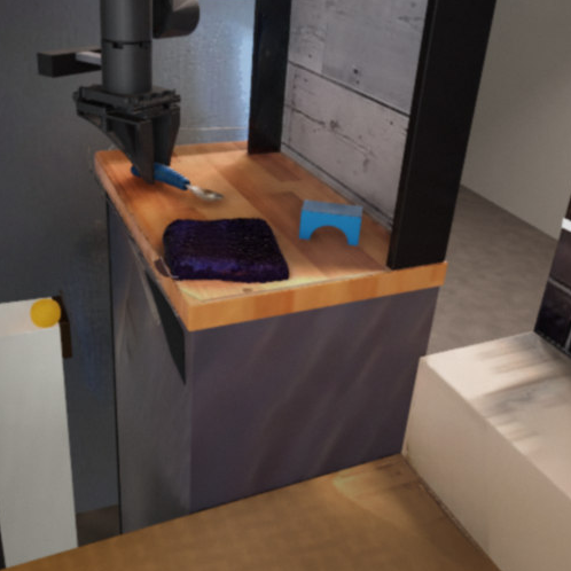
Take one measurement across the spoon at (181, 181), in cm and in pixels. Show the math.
Physical size ≈ 8.8 cm
Edges: (154, 170), (222, 198)
Size in the image = √((222 - 154)² + (198 - 170)²) = 74 px
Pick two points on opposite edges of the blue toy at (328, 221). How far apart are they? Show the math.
Physical size ≈ 5.8 cm
Edges: (300, 218), (359, 226)
Size in the image = √((359 - 300)² + (226 - 218)²) = 60 px
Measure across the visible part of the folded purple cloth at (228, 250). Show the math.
Physical size ≈ 10.5 cm
Edges: (165, 250), (280, 250)
Size in the image = 280 - 165 = 115 px
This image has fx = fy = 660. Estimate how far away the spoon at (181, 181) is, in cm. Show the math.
Distance from the camera = focal length × physical size / size in the image = 660 × 8.8 / 74 = 78.5 cm
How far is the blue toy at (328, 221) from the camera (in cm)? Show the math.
Distance from the camera = focal length × physical size / size in the image = 660 × 5.8 / 60 = 63.8 cm
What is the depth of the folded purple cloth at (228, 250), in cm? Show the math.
Distance from the camera = focal length × physical size / size in the image = 660 × 10.5 / 115 = 60.3 cm
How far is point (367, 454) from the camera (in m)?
0.71
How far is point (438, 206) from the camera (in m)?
0.60
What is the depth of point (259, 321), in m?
0.57
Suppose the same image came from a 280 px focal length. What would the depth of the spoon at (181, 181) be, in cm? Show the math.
Distance from the camera = focal length × physical size / size in the image = 280 × 8.8 / 74 = 33.3 cm
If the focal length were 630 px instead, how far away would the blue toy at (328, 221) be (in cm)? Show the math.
Distance from the camera = focal length × physical size / size in the image = 630 × 5.8 / 60 = 60.9 cm
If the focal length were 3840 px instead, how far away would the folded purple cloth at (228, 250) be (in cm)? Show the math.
Distance from the camera = focal length × physical size / size in the image = 3840 × 10.5 / 115 = 350.6 cm
